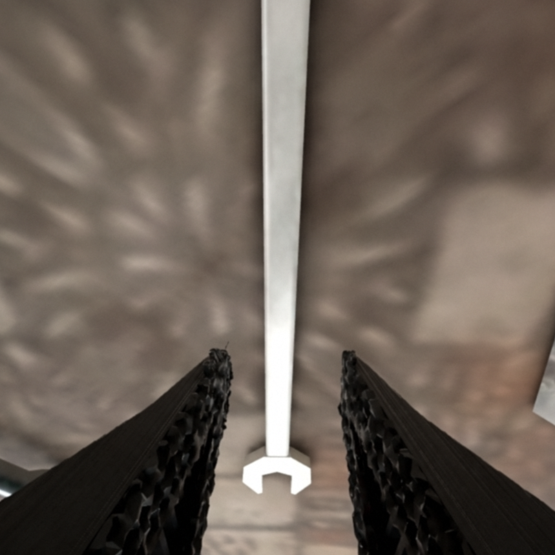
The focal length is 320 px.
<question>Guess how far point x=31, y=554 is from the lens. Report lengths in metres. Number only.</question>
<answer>0.03</answer>
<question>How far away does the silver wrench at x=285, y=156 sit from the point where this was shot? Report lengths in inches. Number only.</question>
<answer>3</answer>
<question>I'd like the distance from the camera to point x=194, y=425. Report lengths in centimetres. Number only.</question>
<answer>7</answer>
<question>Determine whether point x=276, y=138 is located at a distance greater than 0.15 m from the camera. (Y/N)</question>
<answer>N.</answer>
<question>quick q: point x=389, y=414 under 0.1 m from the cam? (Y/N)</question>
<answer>Y.</answer>
